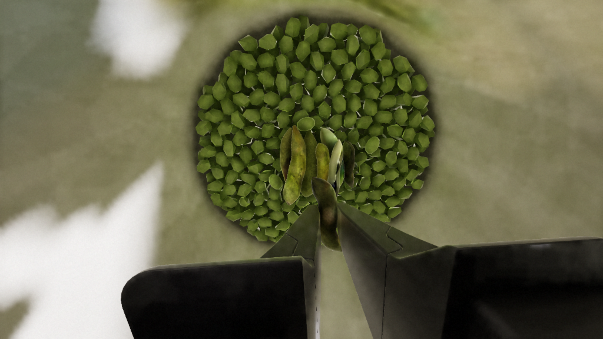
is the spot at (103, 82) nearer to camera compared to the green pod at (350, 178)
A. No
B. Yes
B.
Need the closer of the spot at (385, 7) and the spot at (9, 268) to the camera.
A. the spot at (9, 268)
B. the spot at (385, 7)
A.
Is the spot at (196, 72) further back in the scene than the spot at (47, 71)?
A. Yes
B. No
A.
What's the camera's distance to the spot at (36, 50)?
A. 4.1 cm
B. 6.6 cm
B.
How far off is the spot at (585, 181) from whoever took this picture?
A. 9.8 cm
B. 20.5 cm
A.
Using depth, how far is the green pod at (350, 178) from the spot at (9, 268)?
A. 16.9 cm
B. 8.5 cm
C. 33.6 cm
A.
